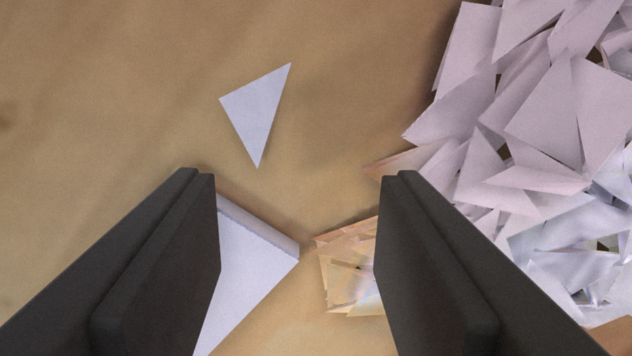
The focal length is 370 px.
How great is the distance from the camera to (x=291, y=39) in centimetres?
8.9

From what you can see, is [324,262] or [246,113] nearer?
[246,113]

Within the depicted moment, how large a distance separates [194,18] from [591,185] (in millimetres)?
109

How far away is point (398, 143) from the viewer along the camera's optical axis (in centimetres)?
10.2

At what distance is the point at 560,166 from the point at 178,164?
9.3 cm

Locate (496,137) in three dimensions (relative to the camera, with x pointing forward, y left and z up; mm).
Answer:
(94, -45, 10)

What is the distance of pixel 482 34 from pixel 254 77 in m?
0.053

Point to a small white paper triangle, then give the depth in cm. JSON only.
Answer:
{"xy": [267, 90], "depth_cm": 9.3}

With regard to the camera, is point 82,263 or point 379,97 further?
point 379,97

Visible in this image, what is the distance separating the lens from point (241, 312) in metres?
0.116

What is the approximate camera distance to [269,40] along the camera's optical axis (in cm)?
8.8

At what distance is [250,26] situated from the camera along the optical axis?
0.285ft

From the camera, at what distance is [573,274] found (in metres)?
0.109

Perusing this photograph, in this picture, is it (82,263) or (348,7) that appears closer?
(82,263)

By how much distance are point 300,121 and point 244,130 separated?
0.048 feet

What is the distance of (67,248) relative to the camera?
11.3 centimetres

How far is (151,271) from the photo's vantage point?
41 millimetres

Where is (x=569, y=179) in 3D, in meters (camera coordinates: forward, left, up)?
(0.082, -0.054, 0.000)
